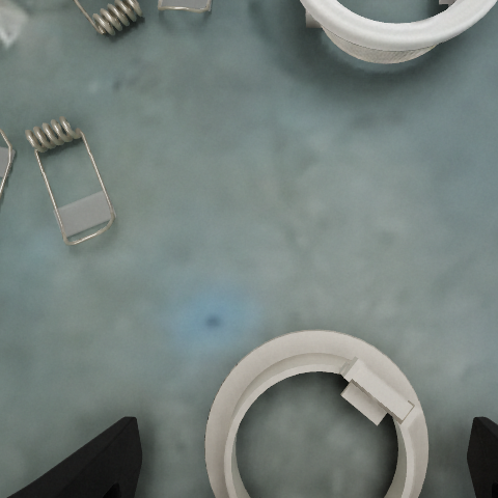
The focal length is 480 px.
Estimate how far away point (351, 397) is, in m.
0.116
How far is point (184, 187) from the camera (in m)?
0.144
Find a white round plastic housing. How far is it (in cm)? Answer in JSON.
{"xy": [380, 387], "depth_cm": 11.0}
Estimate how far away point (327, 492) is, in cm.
13.2
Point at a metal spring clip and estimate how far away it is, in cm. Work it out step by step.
Location: (76, 223)
Opposite edges: (46, 188), (98, 169)
Apparent size = √((98 − 46)² + (188 − 169)²) = 55 px
Physical size ≈ 1.6 cm
Depth = focal length × physical size / apparent size = 480 × 1.6 / 55 = 14.0 cm
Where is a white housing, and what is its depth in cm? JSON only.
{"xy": [435, 29], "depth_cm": 12.1}
